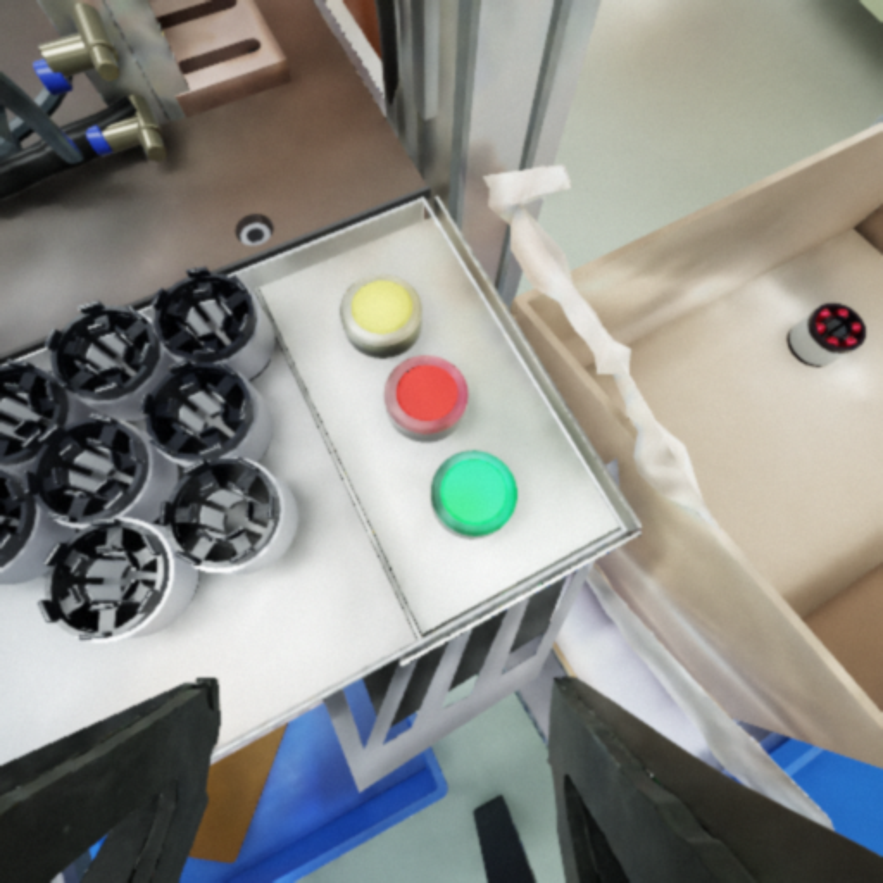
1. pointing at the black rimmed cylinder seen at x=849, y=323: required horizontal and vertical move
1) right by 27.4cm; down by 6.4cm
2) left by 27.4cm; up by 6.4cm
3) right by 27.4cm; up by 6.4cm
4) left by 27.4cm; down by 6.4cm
3) right by 27.4cm; up by 6.4cm
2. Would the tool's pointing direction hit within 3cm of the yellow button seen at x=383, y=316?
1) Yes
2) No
2) No
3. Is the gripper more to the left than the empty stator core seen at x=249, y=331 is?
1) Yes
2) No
2) No
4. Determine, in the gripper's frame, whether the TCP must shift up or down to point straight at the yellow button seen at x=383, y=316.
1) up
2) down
1) up
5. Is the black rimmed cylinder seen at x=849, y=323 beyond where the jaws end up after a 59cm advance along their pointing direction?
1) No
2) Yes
1) No
